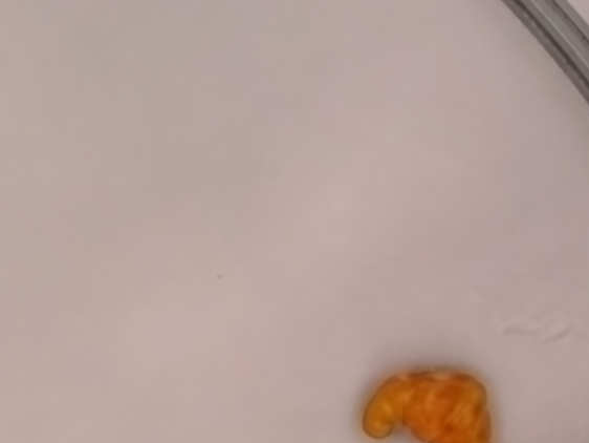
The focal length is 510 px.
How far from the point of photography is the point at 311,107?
245mm

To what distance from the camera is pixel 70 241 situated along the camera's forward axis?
0.787ft

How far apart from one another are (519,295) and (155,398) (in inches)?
7.03

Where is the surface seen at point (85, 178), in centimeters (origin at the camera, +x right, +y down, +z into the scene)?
(-10.5, -2.5, 24.5)

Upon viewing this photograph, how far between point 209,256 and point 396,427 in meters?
0.117

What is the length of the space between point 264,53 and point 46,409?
0.687 ft

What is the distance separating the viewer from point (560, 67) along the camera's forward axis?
9.60 inches

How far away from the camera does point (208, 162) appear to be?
243mm

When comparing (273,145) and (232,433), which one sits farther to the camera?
(273,145)

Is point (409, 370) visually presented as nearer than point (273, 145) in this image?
Yes

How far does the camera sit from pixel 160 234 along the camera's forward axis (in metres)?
0.237

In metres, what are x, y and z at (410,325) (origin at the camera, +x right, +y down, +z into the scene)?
(0.052, 0.046, 0.223)

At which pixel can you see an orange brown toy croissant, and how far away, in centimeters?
(450, 418), 18.9 centimeters

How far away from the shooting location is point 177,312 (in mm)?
230

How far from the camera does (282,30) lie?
0.254m

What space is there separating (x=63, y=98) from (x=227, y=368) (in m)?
0.169

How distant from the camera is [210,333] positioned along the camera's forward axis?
22.7 centimetres
